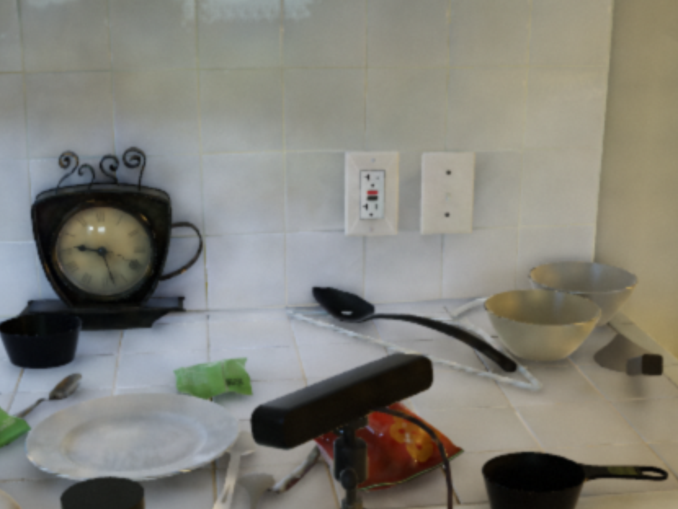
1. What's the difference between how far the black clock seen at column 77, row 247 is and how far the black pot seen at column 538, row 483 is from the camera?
0.41 m
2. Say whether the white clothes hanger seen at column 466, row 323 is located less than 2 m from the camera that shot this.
yes
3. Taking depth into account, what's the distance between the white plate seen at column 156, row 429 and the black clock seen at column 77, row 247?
0.38 m
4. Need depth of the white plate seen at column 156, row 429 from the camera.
1.15 m
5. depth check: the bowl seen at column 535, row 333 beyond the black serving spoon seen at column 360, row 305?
no
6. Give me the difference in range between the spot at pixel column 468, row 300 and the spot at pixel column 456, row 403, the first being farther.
0.35 m
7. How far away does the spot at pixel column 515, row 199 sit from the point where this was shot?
1.56 m
